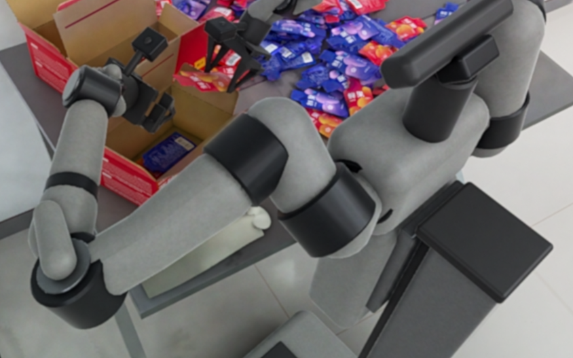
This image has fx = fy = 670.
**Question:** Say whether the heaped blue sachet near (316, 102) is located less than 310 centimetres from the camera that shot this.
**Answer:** Yes

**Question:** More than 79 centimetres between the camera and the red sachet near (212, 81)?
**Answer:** Yes

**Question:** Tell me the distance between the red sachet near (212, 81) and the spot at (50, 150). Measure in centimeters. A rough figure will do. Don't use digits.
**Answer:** Sixty-one centimetres

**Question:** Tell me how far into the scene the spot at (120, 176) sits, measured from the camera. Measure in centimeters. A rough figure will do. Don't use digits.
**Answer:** One hundred twenty-nine centimetres

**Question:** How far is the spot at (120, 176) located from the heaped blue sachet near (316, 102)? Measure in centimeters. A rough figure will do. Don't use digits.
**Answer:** Fifty-one centimetres

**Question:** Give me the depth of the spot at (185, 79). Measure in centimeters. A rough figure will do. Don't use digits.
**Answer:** One hundred eighteen centimetres

